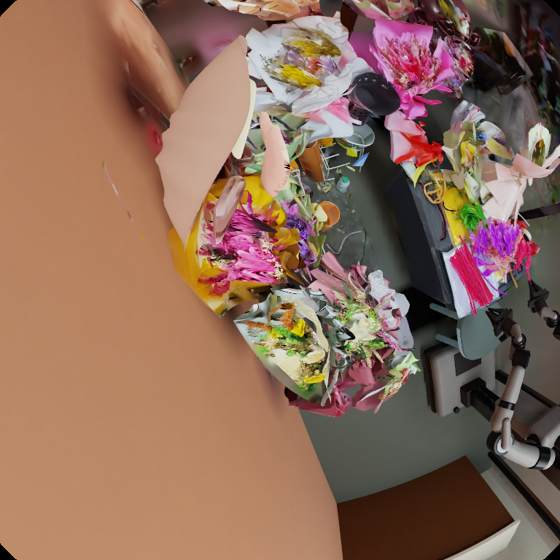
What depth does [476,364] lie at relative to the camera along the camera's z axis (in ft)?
4.08

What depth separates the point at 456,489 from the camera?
1222mm

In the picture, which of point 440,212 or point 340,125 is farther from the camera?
point 440,212

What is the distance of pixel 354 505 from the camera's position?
1515 mm

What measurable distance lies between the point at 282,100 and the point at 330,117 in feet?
0.73

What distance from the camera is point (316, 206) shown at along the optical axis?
90.8 centimetres

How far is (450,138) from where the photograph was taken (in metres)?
0.76

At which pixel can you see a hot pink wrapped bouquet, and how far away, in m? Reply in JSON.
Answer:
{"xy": [418, 76], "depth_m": 0.676}

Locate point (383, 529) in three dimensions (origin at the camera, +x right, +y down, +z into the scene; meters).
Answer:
(0.736, 1.770, 1.176)

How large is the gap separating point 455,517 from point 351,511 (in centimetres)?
81.3

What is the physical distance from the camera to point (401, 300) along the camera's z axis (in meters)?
1.20

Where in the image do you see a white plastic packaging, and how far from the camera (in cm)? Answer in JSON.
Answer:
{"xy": [460, 298], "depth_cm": 93.2}

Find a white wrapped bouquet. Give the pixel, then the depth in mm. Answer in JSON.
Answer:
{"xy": [297, 74], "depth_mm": 659}

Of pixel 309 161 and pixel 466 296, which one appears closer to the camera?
pixel 466 296

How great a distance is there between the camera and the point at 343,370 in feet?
2.43

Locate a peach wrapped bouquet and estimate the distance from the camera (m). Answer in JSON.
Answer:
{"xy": [495, 187], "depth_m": 0.760}

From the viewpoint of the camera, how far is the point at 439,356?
4.193ft

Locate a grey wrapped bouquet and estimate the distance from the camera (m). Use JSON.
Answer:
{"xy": [305, 369], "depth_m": 0.694}

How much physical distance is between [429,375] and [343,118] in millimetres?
1476

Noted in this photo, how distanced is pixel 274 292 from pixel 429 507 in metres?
2.03

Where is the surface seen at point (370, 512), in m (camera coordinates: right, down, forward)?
(0.686, 1.775, 1.383)

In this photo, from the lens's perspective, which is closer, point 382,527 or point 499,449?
point 499,449
